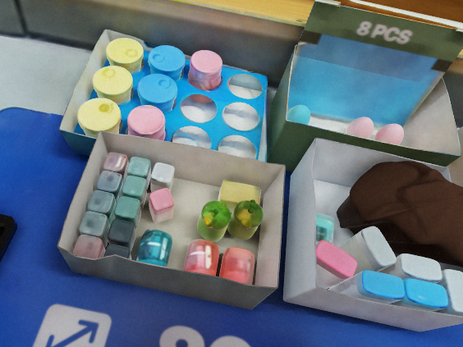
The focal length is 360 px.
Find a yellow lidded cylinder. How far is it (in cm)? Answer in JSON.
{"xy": [112, 81], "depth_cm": 43.4}
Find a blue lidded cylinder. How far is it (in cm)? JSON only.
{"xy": [154, 84], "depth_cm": 43.9}
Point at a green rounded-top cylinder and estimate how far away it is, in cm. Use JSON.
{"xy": [252, 218], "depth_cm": 35.6}
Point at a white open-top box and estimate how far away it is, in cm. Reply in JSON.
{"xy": [309, 193], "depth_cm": 36.0}
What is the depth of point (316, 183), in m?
0.449
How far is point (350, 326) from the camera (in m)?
0.365
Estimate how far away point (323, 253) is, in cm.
31.7
